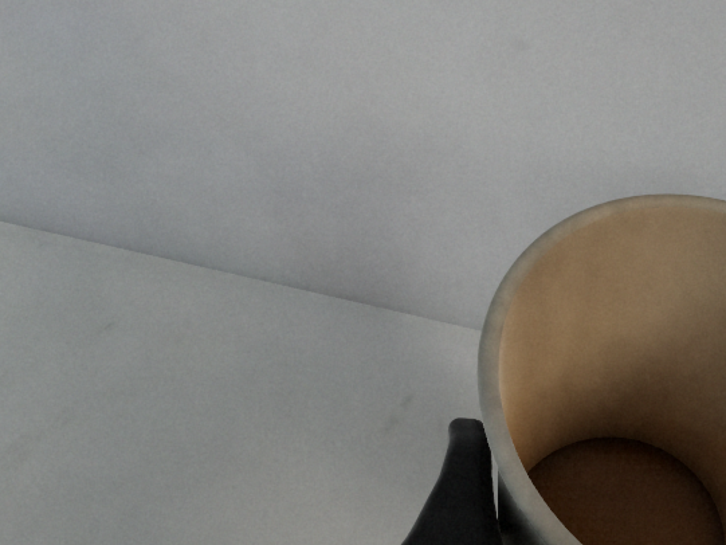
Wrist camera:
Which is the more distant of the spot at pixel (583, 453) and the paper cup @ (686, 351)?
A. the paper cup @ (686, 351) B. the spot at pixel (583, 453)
B.
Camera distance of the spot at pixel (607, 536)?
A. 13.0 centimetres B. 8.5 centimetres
A.
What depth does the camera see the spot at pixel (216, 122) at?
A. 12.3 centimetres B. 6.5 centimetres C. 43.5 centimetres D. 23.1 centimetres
D.
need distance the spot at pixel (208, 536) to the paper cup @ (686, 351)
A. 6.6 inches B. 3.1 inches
A.
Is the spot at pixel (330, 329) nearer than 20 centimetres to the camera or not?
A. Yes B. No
B.
